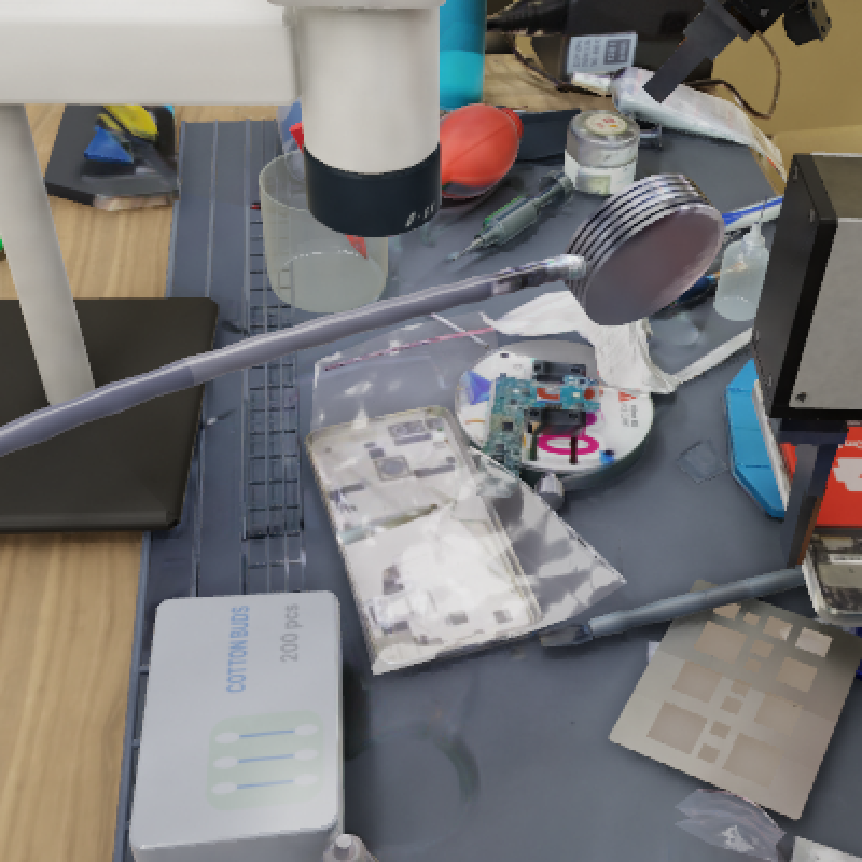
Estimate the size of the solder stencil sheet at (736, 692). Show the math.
Actual size ≈ 8.2 cm
Endpoints: (650, 659), (833, 730)
Size in pixels = √((833 - 650)² + (730 - 659)²) = 196 px
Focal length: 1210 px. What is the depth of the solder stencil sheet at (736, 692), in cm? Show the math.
Distance = focal length × actual size / size in pixels = 1210 × 8.2 / 196 = 50.6 cm
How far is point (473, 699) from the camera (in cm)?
51.7
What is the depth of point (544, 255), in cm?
77.3
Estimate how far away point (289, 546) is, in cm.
57.5
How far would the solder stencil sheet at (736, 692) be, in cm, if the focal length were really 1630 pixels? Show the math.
Distance = focal length × actual size / size in pixels = 1630 × 8.2 / 196 = 68.2 cm
